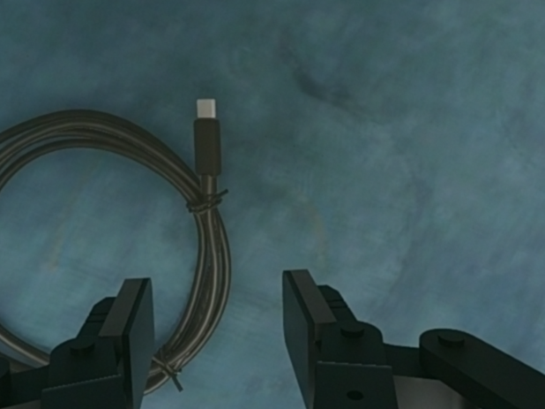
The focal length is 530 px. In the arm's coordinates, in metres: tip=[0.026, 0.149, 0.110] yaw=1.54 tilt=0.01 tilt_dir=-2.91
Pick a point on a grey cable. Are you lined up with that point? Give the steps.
Grey cable: at (197, 198)
Going straight down, the gripper lands at: (216, 253)
Error right in the image ~ -0.007 m
Error up in the image ~ 0.021 m
Image right, in the arm's axes = (cos(yaw), sin(yaw)) = (cos(1.54), sin(1.54)) = (0.031, 1.000)
Image up, in the arm's axes = (-sin(yaw), cos(yaw)) = (-1.000, 0.031)
Move = error right * image right + error up * image up = -0.007 * (0.031, 1.000) + 0.021 * (-1.000, 0.031) = (-0.021, -0.006) m
New position = tip + move = (0.026, 0.149) + (-0.021, -0.006) = (0.005, 0.143) m
Distance to move = sqrt((-0.021)**2 + (-0.006)**2) = 0.022 m
Lined up (within 0.02 m)? 0.022 >= 0.02, so no
